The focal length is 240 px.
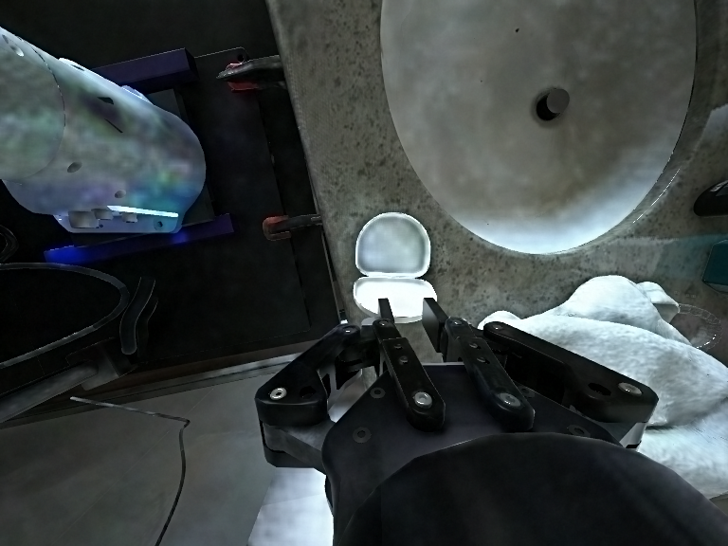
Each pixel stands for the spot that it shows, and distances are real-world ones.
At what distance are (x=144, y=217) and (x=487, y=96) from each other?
1.782ft

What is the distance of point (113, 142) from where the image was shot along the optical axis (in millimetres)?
219

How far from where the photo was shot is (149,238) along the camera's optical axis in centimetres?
34.7

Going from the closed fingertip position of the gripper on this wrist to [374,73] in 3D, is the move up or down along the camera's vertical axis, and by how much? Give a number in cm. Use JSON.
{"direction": "up", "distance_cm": 23.5}

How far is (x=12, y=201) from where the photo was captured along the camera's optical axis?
0.359 meters

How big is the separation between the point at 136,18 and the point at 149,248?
0.329m

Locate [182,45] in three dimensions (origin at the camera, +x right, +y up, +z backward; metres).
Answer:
(-0.263, 0.329, -0.343)

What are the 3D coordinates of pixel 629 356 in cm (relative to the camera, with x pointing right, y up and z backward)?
(22.6, -7.1, -20.2)

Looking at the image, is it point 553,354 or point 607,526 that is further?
point 553,354

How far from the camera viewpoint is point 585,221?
1.068 ft

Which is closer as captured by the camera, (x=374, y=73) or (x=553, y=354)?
(x=553, y=354)

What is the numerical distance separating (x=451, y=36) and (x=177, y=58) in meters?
0.385

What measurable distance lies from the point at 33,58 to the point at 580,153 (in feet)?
2.052

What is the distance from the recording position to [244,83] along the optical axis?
1.068ft

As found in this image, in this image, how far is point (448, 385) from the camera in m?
0.085

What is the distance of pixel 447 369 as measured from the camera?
9.4 centimetres

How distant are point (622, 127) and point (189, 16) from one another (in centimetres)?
63.6

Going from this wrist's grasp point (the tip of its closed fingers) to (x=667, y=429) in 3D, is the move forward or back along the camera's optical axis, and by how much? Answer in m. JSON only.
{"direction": "forward", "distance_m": 0.032}

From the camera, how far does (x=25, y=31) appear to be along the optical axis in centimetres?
34.1

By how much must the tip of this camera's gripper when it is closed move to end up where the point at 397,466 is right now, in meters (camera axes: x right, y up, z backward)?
(-0.022, -0.021, 0.113)

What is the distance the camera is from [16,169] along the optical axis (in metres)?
0.179

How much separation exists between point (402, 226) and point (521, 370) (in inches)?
7.21

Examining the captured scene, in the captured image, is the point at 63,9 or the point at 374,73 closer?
the point at 374,73

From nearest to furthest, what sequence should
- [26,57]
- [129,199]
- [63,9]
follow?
[26,57] → [129,199] → [63,9]

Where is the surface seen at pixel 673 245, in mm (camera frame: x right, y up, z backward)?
(352, 32, -269)

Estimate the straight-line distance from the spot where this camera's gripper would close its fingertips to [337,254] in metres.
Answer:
0.125

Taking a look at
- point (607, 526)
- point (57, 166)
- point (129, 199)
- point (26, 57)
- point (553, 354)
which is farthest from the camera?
point (129, 199)
